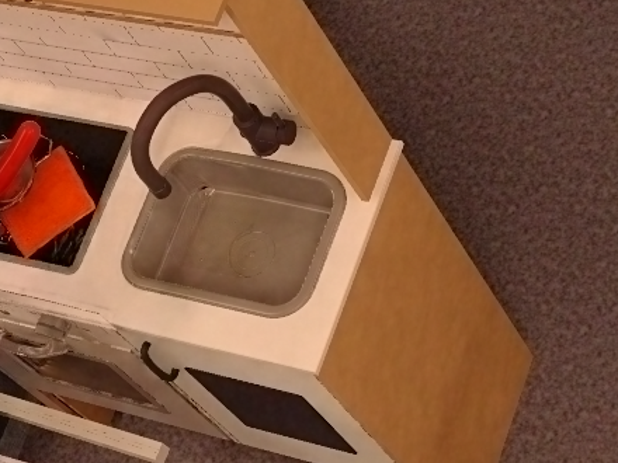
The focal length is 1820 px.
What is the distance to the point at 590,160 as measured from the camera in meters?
2.652

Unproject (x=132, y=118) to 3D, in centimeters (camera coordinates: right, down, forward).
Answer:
(-20.9, -13.4, 215.5)

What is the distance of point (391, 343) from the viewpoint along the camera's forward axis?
2.106 metres

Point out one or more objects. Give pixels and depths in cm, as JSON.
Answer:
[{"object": "toy oven door", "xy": [56, 365], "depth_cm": 237.5}]

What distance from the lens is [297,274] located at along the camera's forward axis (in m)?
2.053

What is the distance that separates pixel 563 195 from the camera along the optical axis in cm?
264.2

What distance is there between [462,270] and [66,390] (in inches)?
23.41

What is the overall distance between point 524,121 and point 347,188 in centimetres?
77.5

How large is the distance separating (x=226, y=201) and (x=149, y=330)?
20.2 cm

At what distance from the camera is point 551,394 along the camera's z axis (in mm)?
2513

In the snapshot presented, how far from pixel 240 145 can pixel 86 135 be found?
0.205 meters

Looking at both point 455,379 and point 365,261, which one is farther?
point 455,379

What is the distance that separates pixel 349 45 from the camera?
289.4cm

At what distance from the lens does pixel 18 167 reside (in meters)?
2.127

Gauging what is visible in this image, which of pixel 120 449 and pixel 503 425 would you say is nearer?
pixel 120 449

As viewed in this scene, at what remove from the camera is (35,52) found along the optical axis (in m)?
2.141

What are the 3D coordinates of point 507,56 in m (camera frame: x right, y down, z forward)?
(0.303, -0.267, 2.780)
